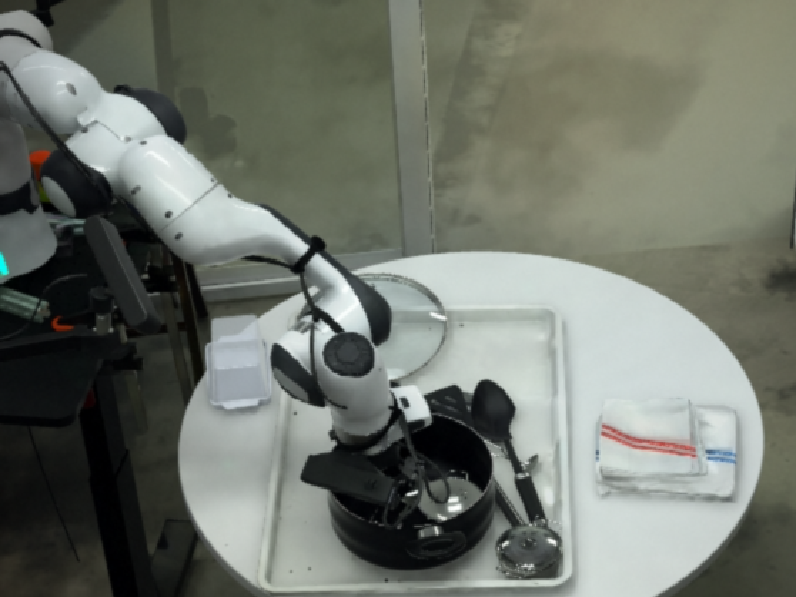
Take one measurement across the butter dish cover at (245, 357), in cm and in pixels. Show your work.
Actual size ~ 8.7 cm
Opposite edges: (212, 360), (265, 356)
Size in pixels = sqrt((265 - 212)**2 + (360 - 356)**2) = 53 px
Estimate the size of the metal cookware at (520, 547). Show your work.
Actual size ~ 9.2 cm
Opposite edges: (496, 547), (560, 547)
Size in pixels = 560 - 496 = 64 px
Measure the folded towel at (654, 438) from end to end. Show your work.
Actual size ~ 15.8 cm
Opposite edges: (600, 438), (701, 438)
Size in pixels = 701 - 600 = 101 px
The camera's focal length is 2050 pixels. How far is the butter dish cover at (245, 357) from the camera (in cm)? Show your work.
Depth = focal length * actual size / size in pixels = 2050 * 8.7 / 53 = 336.5 cm
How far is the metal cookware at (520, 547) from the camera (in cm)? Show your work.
Depth = focal length * actual size / size in pixels = 2050 * 9.2 / 64 = 294.7 cm
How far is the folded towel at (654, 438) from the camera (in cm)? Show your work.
Depth = focal length * actual size / size in pixels = 2050 * 15.8 / 101 = 320.7 cm
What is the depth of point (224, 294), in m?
4.605
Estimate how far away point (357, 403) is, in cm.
272.5
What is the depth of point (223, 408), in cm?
322.8
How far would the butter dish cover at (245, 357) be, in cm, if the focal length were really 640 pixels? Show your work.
Depth = focal length * actual size / size in pixels = 640 * 8.7 / 53 = 105.1 cm
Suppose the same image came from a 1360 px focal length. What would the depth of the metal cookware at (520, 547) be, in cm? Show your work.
Depth = focal length * actual size / size in pixels = 1360 * 9.2 / 64 = 195.5 cm
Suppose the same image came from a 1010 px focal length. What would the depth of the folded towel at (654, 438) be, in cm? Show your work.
Depth = focal length * actual size / size in pixels = 1010 * 15.8 / 101 = 158.0 cm
